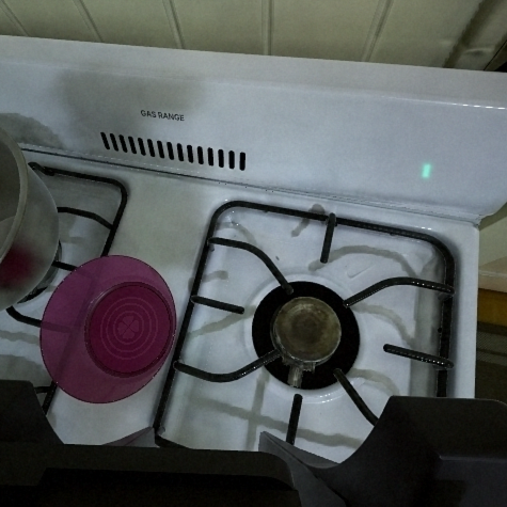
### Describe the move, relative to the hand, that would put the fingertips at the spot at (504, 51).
right 211 mm, up 192 mm, forward 151 mm

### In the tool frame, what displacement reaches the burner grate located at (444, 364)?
right 174 mm, down 26 mm, forward 82 mm

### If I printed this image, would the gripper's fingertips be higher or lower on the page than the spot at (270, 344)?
lower

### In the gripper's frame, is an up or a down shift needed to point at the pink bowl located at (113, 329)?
down

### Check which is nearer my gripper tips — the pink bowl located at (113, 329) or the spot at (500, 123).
the pink bowl located at (113, 329)

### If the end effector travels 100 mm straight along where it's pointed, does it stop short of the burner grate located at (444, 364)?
no

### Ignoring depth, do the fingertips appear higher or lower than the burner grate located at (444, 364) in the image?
lower

